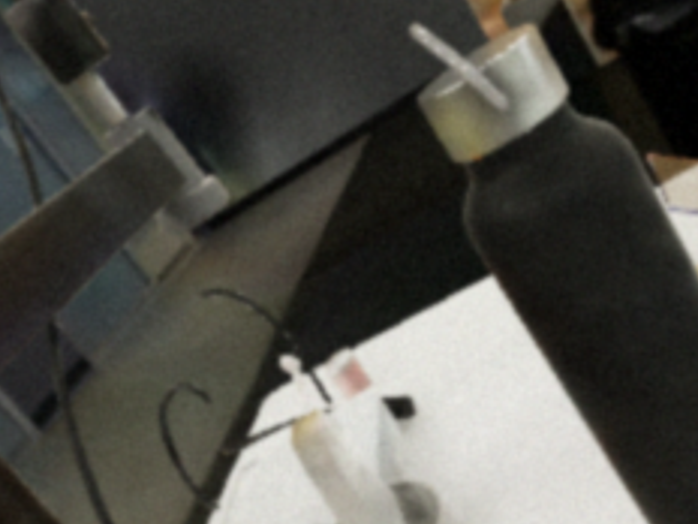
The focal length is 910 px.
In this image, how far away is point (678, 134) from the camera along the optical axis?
193.6 cm

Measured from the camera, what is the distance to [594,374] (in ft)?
1.163

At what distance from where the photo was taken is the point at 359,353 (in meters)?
1.017

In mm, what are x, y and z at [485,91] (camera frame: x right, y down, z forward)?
(48, -57, 319)

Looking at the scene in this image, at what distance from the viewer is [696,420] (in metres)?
0.352

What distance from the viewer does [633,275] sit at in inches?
13.25

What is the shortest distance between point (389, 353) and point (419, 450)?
0.237m

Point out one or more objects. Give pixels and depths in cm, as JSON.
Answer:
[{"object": "black bottle", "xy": [570, 188], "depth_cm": 32.9}]

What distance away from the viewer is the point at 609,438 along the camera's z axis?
0.372 meters

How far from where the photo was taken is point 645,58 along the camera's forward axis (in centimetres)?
188.9

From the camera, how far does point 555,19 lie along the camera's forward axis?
187.6cm

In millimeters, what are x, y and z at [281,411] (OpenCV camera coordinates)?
(-72, 169, 1009)
